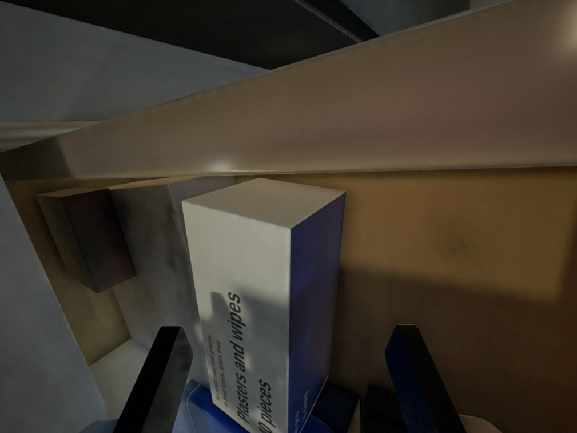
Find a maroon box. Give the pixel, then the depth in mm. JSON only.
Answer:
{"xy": [84, 247], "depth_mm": 152}

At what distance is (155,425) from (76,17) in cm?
20.8

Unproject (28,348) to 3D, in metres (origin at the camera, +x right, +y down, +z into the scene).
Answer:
(-0.095, 0.048, 0.091)

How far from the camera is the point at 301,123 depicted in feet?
0.12

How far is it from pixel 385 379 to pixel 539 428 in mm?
66

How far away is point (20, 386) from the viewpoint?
0.294ft

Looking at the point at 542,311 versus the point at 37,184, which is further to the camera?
the point at 37,184

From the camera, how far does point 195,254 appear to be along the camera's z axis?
0.373 ft

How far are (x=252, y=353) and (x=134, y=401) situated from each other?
5.5cm

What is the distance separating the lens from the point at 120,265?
169 millimetres

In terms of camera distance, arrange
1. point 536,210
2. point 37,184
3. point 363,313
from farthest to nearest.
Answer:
point 37,184, point 363,313, point 536,210

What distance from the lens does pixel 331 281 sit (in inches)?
5.21

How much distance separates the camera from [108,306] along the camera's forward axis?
223 mm

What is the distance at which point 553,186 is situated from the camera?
0.281 feet

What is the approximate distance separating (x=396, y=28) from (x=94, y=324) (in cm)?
36.4

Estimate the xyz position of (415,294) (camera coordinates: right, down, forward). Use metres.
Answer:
(0.063, 0.038, 0.123)

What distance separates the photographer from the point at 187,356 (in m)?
0.09

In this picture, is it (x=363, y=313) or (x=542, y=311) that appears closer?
(x=542, y=311)
